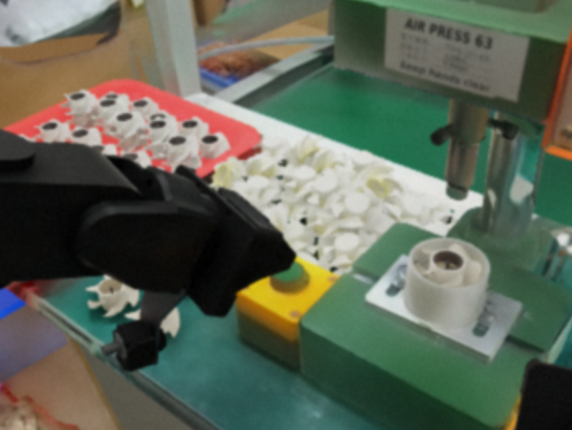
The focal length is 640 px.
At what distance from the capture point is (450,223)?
63.9cm

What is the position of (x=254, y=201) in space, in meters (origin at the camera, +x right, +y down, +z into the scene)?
(-0.031, -0.013, 0.632)

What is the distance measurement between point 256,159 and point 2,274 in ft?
1.21

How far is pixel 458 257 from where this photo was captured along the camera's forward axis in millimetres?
450

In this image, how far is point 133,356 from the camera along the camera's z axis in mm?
428

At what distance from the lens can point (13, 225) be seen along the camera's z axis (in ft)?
1.03

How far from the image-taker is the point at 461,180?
0.40 metres

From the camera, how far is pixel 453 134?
0.38 m

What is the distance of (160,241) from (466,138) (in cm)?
18.7

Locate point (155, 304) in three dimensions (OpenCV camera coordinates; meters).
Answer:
(-0.089, 0.061, 0.432)

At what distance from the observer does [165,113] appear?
83.3 centimetres

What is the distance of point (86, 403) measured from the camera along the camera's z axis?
113.2cm

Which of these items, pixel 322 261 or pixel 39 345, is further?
pixel 39 345

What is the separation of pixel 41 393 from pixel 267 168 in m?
0.73

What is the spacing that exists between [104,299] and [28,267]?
238mm

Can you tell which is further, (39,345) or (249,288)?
(39,345)

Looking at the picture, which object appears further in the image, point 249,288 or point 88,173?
point 249,288
